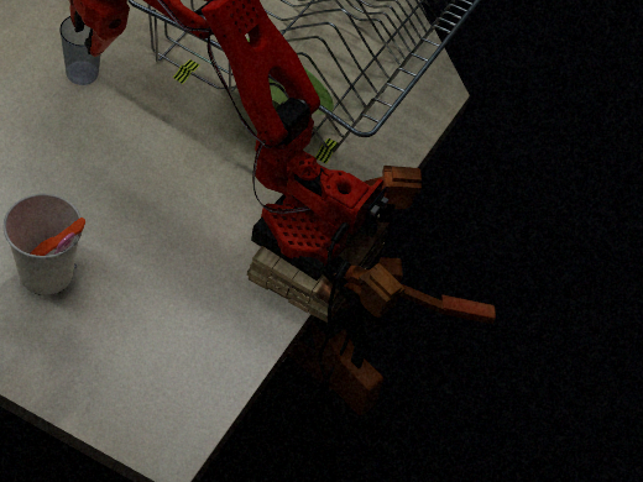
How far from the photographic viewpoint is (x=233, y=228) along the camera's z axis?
1523 mm

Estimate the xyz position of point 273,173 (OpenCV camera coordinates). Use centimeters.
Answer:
(-4.7, -6.6, 145.1)

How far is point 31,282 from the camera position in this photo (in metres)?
1.426

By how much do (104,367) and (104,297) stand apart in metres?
0.080

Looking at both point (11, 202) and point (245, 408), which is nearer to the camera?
point (245, 408)

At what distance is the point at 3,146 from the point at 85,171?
0.090 meters

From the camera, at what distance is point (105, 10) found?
1448 mm

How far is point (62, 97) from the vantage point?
159.2 cm

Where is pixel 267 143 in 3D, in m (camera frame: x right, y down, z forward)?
(-0.050, -0.090, 1.378)

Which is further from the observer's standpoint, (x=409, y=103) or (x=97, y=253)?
(x=409, y=103)

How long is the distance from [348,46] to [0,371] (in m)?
0.520

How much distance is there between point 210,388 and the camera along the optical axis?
1.412 metres

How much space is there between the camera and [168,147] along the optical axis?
1.572 m

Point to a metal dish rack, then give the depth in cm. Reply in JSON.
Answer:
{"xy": [401, 97], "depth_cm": 153.2}

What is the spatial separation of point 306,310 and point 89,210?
0.806 ft

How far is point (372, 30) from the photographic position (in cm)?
170.7

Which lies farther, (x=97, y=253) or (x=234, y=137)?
(x=234, y=137)

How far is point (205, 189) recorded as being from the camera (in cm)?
154.6
